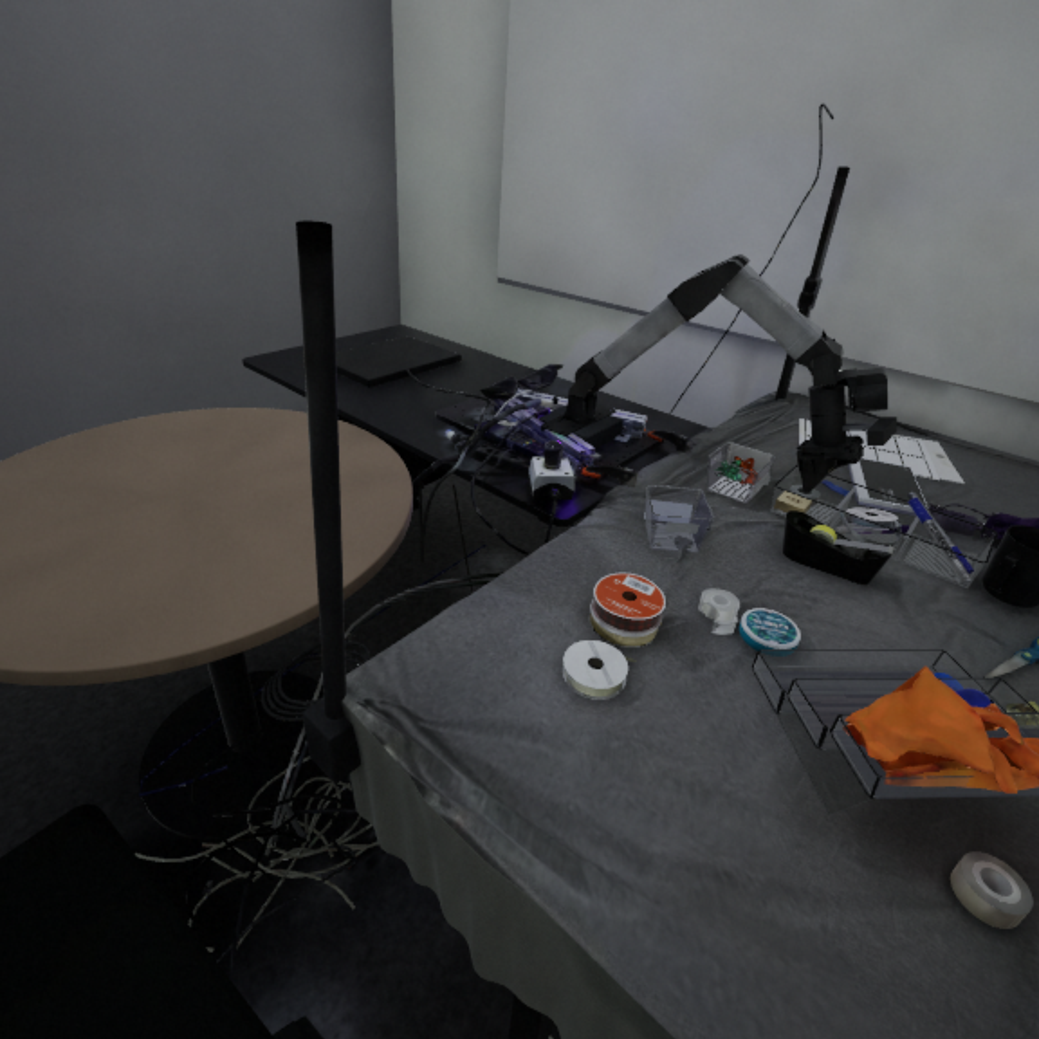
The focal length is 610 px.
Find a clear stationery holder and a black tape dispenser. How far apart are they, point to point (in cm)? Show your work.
Clear stationery holder: at (668, 522), depth ≈ 98.8 cm
Black tape dispenser: at (825, 558), depth ≈ 98.6 cm
Difference in the image plane ≈ 26.0 cm
Depth difference = 98.8 - 98.6 = 0.2 cm
Distance = √(difference in the image plane² + depth difference²) = √(26.0² + 0.2²) = 26.0 cm
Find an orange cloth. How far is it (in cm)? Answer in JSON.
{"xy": [951, 729], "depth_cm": 56.8}
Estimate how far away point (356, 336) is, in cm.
200.3
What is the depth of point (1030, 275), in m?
1.31
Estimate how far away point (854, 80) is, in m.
1.41
